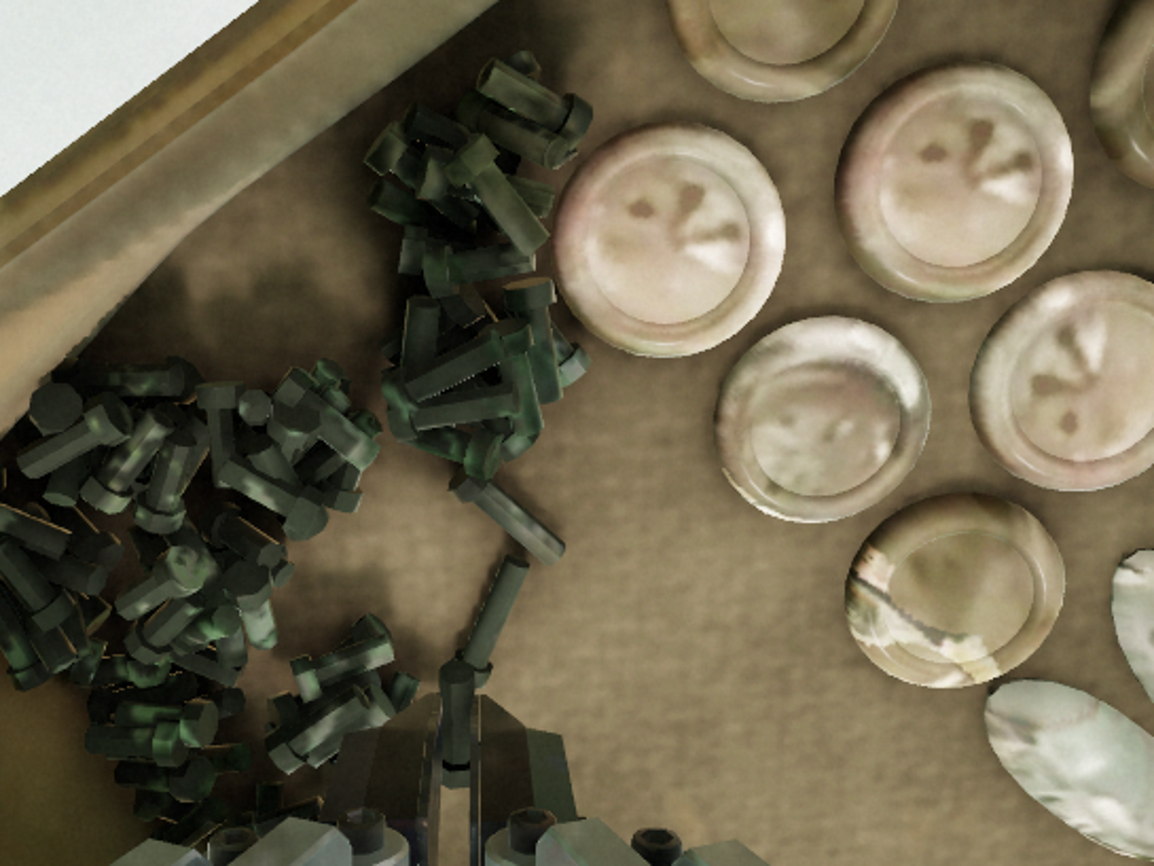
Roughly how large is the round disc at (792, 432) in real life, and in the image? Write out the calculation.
True size ≈ 4.2 cm
Edge pixels: (722, 468), (920, 369)
Apparent size = √((920 − 722)² + (468 − 369)²) = 221 px
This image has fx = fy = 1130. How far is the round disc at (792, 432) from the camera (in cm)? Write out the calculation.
Depth = focal length × true size / apparent size = 1130 × 4.2 / 221 = 21.5 cm
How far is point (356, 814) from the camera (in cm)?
12.1
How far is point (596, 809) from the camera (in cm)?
25.5
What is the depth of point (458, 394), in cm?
20.0
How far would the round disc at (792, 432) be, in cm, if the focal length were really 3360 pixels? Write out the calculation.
Depth = focal length × true size / apparent size = 3360 × 4.2 / 221 = 63.9 cm
